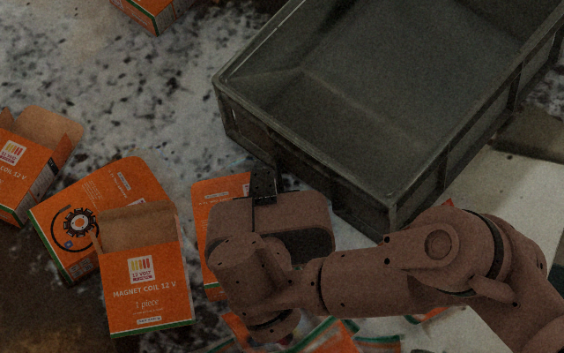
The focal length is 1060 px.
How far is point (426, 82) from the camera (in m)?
1.508
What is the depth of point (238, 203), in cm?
129.0
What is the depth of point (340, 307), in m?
0.997
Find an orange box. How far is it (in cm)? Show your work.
Location: (130, 276)
Edge pixels: (130, 205), (152, 331)
Size in pixels = √((152 − 130)² + (331 − 205)²) = 128 px
True size ≈ 16.6 cm
Depth = focal length × true size / size in pixels = 1060 × 16.6 / 128 = 137.5 cm
